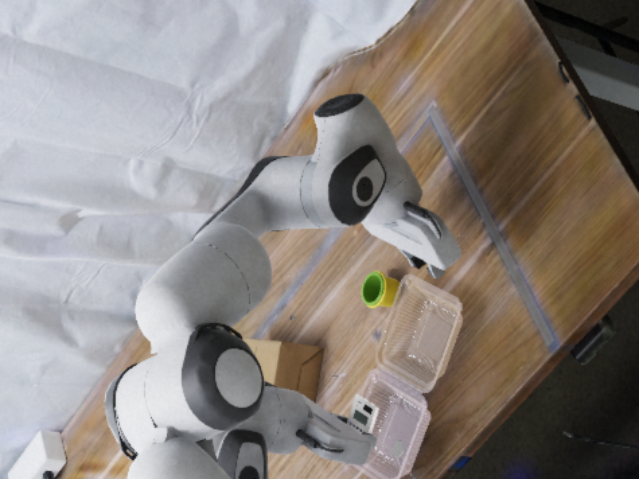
<question>Between the clear clamshell container at column 431, row 333 and the white power box at column 26, row 476, what's closest to the camera? Return JSON.</question>
<answer>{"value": "clear clamshell container"}</answer>
<question>Is the spot at pixel column 254, row 183 less than 20 feet out from the lens? Return JSON.</question>
<answer>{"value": true}</answer>
<question>Looking at this photo, what's the depth of the spot at pixel column 385, row 219? In feet, please. No need to be exact. Return JSON.</question>
<answer>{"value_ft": 7}</answer>
<question>How far does the camera sit from the white calculator at column 358, row 417? In feet, please. No need to be exact. Return JSON.</question>
<answer>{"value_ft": 8}</answer>
